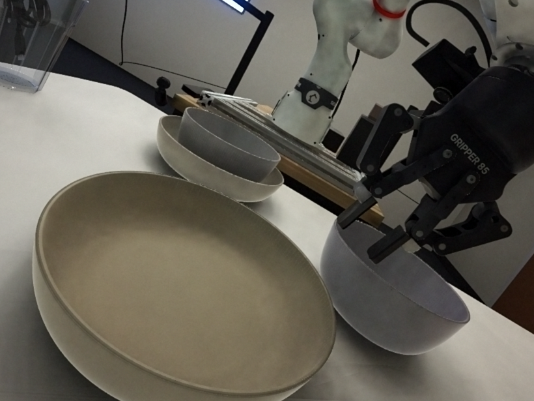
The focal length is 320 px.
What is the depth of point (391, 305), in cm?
28.6
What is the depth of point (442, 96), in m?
0.32
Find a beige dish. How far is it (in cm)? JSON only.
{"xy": [155, 298], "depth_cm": 22.9}
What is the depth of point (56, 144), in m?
0.35
